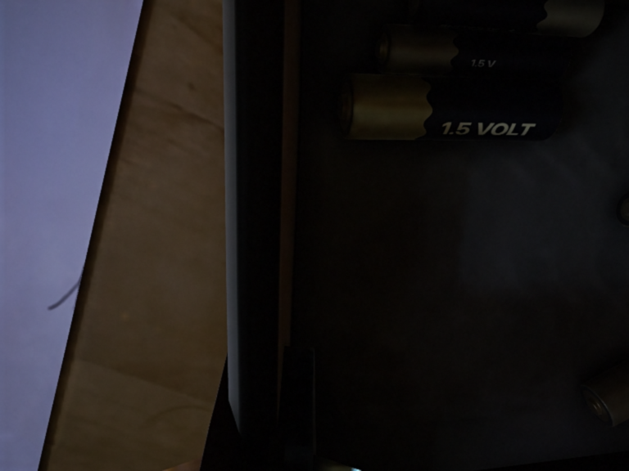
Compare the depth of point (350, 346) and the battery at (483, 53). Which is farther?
point (350, 346)
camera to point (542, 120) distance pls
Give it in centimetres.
11.0 centimetres
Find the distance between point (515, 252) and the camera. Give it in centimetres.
13.6 centimetres
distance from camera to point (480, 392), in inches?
5.9 inches
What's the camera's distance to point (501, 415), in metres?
0.153 metres
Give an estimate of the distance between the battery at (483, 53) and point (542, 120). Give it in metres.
0.020 metres
